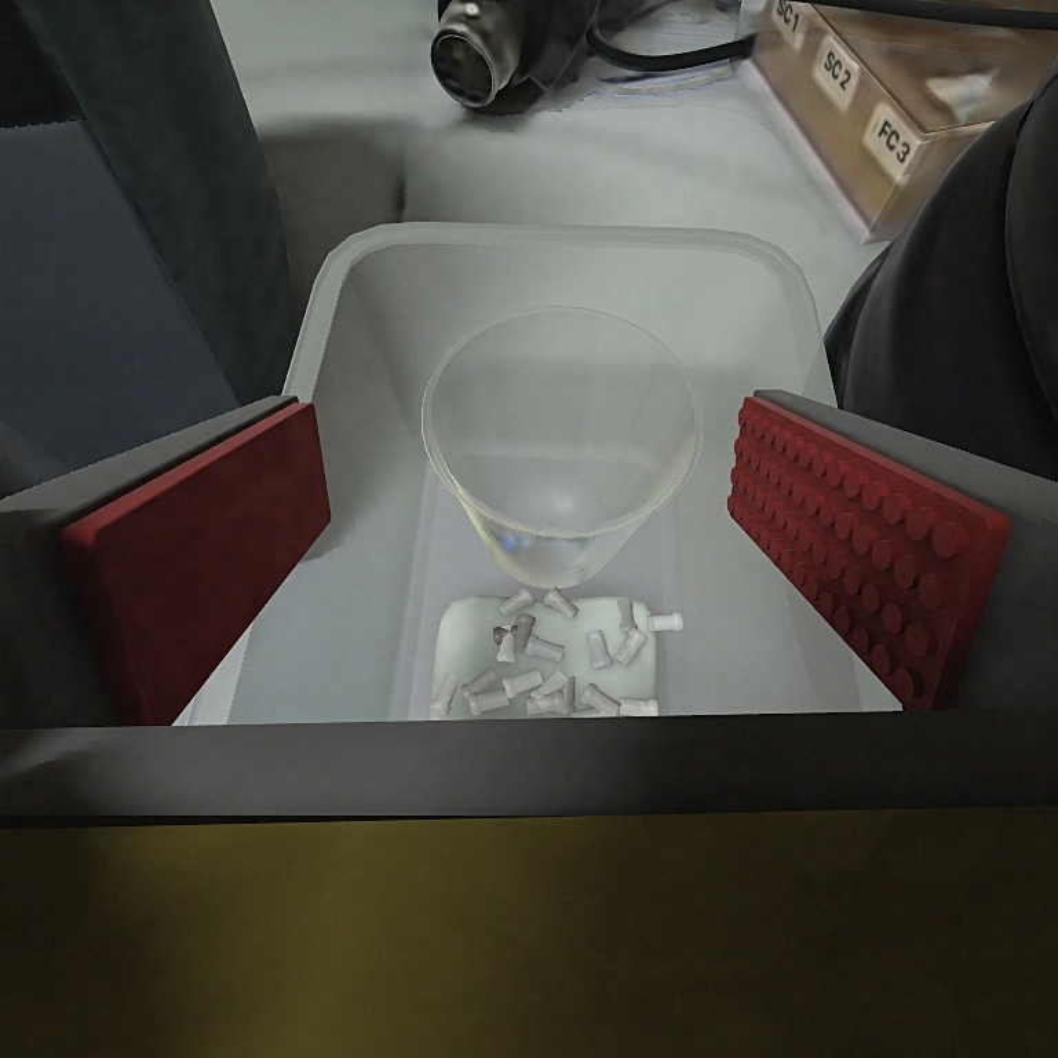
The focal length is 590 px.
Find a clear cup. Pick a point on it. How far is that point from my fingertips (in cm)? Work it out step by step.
Where the fingertips would meet: at (527, 449), depth ≈ 10.9 cm
Clear cup: at (623, 412), depth ≈ 16.9 cm
Ahead = object depth - fingertip depth = 16.9 - 10.9 = 6.0 cm
Right of the fingertips ≈ 2.7 cm
Down from the fingertips ≈ -1.9 cm
Straight-line distance = sqrt(ahead^2 + right^2 + down^2) = sqrt(6.0^2 + 2.7^2 + (-1.9)^2) = 6.8 cm
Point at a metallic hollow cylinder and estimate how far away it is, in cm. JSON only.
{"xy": [484, 37], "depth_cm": 25.3}
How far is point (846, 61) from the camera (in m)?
0.242
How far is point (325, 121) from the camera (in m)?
0.295
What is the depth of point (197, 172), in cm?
14.2
